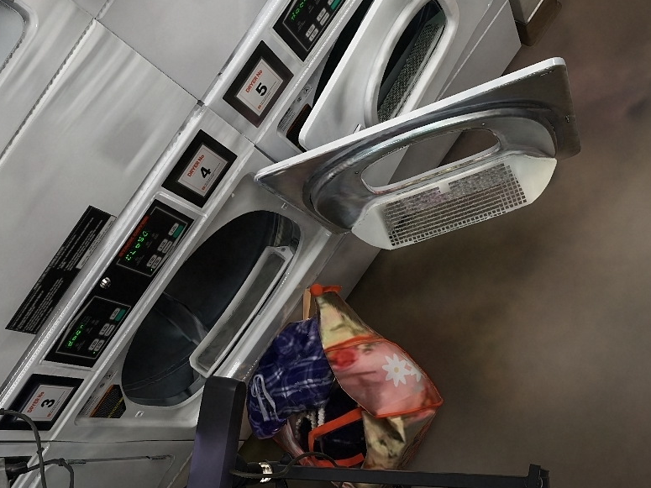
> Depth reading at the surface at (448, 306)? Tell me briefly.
2.13 m or so.
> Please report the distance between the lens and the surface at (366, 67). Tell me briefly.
About 1.47 m.
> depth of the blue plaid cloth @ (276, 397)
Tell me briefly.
The camera is 1.92 m from the blue plaid cloth @ (276, 397).
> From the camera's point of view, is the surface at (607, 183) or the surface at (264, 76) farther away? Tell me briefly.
The surface at (607, 183) is the more distant one.
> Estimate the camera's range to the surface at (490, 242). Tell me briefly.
I'd estimate 2.12 m.
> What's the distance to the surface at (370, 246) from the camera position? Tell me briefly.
Roughly 2.07 m from the viewpoint.
